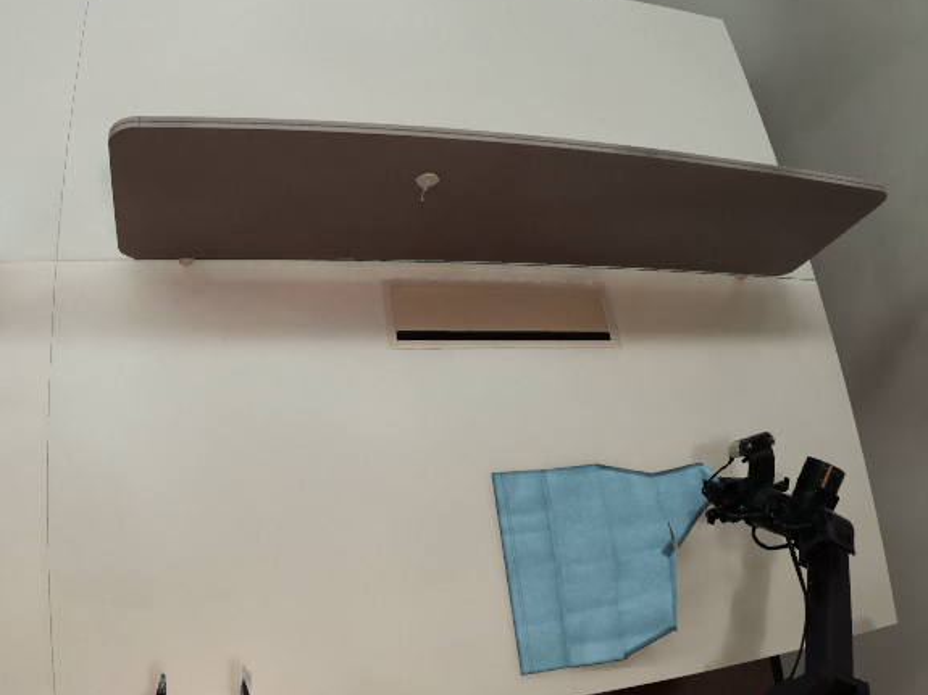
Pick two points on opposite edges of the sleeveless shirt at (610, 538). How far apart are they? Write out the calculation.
Physical span ~ 29.5 cm
Edge pixels: (600, 464), (628, 656)
Apparent span = sqrt((628 - 600)**2 + (656 - 464)**2) = 194 px
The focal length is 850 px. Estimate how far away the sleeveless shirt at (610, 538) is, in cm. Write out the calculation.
Distance from the camera = focal length * physical span / apparent span = 850 * 29.5 / 194 = 129.3 cm
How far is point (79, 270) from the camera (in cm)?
119.1
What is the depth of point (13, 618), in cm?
100.1
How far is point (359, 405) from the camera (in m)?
1.243
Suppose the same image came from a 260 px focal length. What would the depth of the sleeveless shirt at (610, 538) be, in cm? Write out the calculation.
Distance from the camera = focal length * physical span / apparent span = 260 * 29.5 / 194 = 39.5 cm
